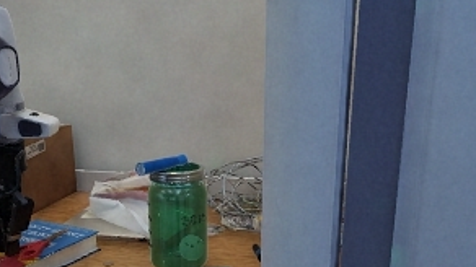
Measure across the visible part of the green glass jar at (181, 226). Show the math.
Physical size ≈ 9.1 cm
Edge pixels: (148, 226), (206, 226)
Apparent size = 206 − 148 = 58 px
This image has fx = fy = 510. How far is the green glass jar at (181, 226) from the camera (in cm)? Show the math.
Depth = focal length × physical size / apparent size = 510 × 9.1 / 58 = 80.0 cm
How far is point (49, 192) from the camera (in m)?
1.158
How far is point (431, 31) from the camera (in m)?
0.362
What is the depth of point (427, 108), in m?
0.372
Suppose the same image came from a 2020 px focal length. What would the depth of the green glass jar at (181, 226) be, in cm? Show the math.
Depth = focal length × physical size / apparent size = 2020 × 9.1 / 58 = 316.9 cm
